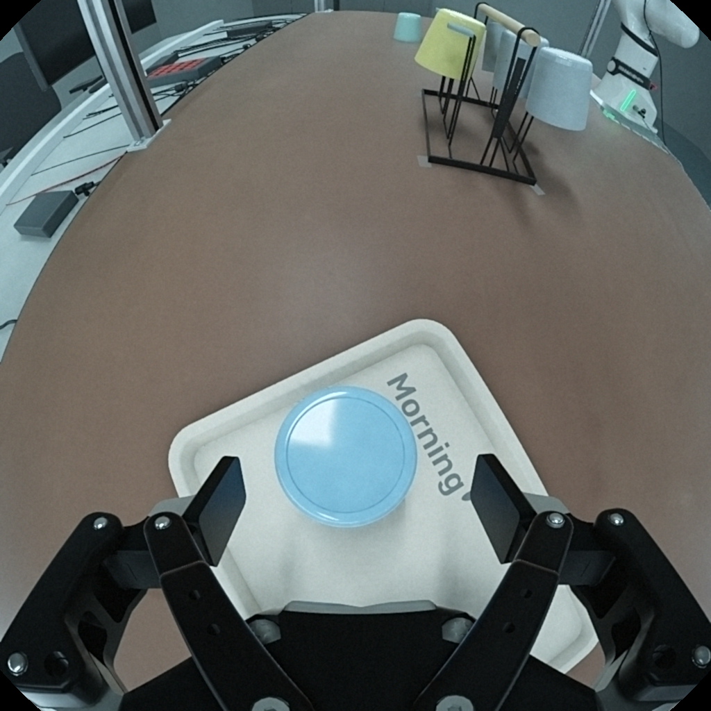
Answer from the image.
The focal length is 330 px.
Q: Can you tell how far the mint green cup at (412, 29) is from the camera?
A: ~53.7 cm
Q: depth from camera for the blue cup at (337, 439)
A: ~12.5 cm
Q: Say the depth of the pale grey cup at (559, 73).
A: ~18.8 cm
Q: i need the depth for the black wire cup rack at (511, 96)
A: ~22.3 cm
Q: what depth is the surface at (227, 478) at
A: ~9.8 cm
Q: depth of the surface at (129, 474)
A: ~19.0 cm
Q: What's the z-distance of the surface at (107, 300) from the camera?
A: ~24.6 cm
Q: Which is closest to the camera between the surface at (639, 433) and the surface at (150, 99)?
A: the surface at (639, 433)
